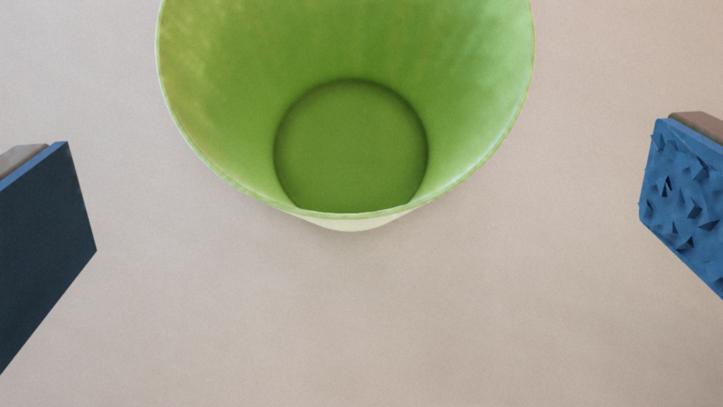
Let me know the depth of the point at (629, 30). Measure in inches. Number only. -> 8.1
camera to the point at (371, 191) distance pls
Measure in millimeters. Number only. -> 191
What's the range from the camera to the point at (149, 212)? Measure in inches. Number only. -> 7.5
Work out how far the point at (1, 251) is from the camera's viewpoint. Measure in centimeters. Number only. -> 7.4
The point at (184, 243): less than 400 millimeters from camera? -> yes
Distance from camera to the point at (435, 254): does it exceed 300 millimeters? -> no
